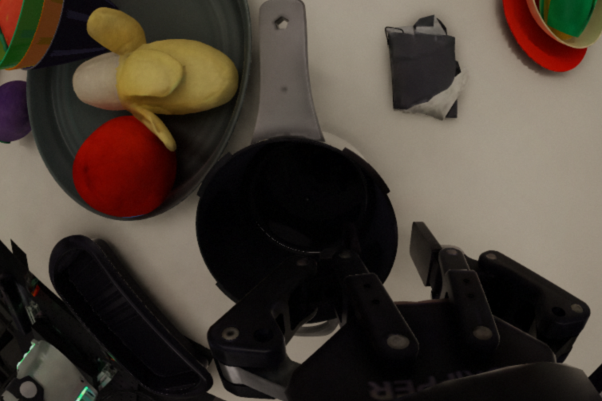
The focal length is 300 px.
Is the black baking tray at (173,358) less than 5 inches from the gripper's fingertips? No.
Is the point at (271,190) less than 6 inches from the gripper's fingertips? Yes.
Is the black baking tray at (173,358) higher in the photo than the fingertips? No.
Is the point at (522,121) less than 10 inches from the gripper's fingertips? Yes.
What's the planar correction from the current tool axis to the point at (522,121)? 5.0 inches right / 2.9 inches up.
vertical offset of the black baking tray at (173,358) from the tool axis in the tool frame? 8.7 inches down.
